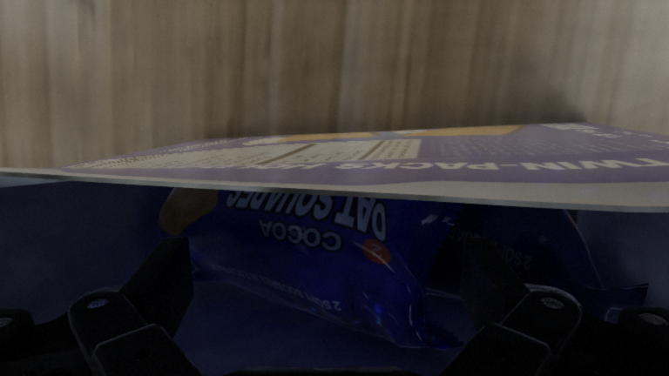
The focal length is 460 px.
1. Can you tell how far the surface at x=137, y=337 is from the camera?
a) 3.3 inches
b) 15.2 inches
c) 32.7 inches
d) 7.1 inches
a)
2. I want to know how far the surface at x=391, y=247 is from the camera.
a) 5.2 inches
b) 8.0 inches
a)
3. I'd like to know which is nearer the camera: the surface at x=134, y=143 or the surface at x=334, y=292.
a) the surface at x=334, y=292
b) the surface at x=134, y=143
a)
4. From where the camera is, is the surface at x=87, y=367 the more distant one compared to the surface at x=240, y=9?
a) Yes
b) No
b)
